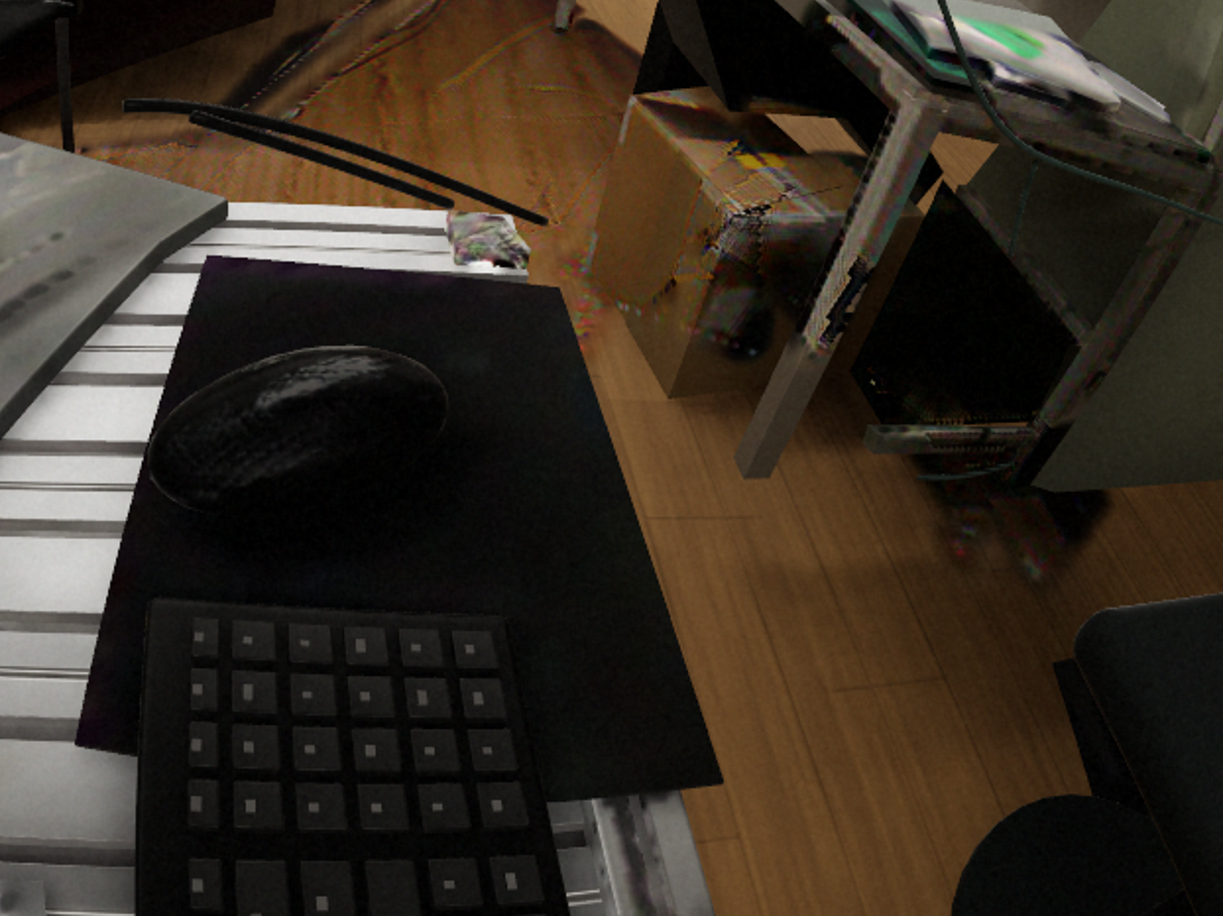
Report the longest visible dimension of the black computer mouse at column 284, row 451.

About 10.9 centimeters

